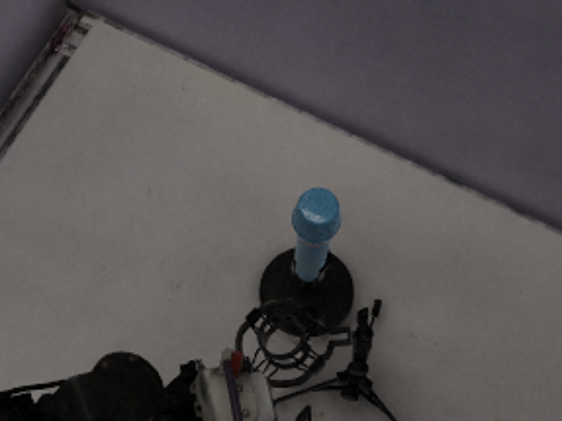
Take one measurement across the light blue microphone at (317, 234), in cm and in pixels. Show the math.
True size ≈ 3.6 cm
Opposite edges: (296, 234), (334, 234)
Size in the image = 334 - 296 = 38 px
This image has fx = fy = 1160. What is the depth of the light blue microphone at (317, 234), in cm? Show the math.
Depth = focal length × true size / size in the image = 1160 × 3.6 / 38 = 109.9 cm
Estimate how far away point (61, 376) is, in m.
1.393
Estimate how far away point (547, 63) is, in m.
1.178
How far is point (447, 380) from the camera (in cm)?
137.7
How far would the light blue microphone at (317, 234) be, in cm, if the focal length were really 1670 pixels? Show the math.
Depth = focal length × true size / size in the image = 1670 × 3.6 / 38 = 158.2 cm
